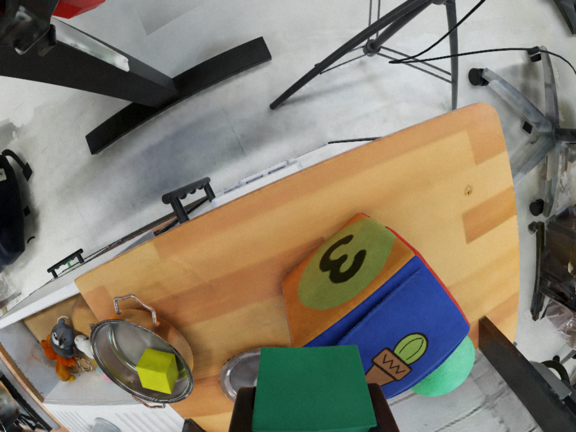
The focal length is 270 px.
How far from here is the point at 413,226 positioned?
0.190m

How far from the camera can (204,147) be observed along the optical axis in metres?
0.724

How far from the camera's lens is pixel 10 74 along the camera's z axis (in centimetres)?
18.9

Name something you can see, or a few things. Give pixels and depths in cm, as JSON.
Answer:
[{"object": "colourful number cube", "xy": [414, 327], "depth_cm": 11.5}, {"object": "grey plush toy", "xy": [61, 347], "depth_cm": 27.1}, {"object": "silver pan", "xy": [114, 353], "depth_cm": 20.7}, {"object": "light stand", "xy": [370, 48], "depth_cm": 54.5}, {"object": "chair", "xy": [549, 148], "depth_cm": 60.9}, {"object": "yellow cube", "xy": [159, 370], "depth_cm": 18.8}]

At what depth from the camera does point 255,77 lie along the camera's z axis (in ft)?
2.230

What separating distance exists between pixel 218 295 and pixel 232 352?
6.0 centimetres

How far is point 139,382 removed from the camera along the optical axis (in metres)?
0.207

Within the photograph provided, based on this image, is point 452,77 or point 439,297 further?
point 452,77

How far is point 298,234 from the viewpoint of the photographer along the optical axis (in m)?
0.189

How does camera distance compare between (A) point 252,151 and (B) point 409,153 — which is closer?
(B) point 409,153

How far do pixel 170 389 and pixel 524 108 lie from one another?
1067 millimetres

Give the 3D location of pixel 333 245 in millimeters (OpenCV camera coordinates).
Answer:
(29, 19, 172)

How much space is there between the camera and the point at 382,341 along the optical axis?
0.368 ft

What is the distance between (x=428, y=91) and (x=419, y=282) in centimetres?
79.8

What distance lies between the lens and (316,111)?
0.708 m

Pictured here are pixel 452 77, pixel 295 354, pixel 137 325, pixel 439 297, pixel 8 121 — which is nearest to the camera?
pixel 295 354

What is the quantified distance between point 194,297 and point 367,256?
138mm

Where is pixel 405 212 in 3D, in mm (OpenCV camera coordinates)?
(86, -2, 187)
